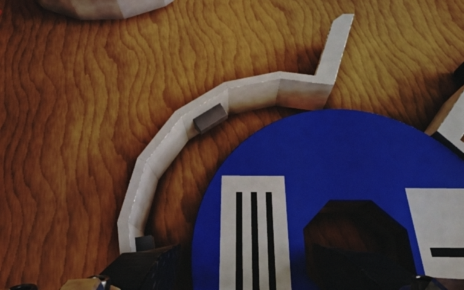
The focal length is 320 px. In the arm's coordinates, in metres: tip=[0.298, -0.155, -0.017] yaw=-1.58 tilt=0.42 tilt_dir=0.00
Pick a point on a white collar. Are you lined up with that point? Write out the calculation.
White collar: pixel (258, 90)
Going straight down, the gripper lands at: (246, 253)
Gap right in the image: about 0.007 m
Gap up in the image: about 0.075 m
Image right, in the arm's axes = (cos(yaw), sin(yaw)) = (cos(-1.58), sin(-1.58)) = (-0.009, -1.000)
Image up, in the arm's axes = (-sin(yaw), cos(yaw)) = (1.000, -0.009)
Move = gap right * image right + gap up * image up = 0.007 * (-0.009, -1.000) + 0.075 * (1.000, -0.009) = (0.075, -0.008) m
Target = tip + move = (0.298, -0.155) + (0.075, -0.008) = (0.373, -0.163) m
Length of the move = sqrt(0.075^2 + (-0.008)^2) = 0.075 m
Lined up (within 0.02 m)? 0.075 >= 0.02, so no
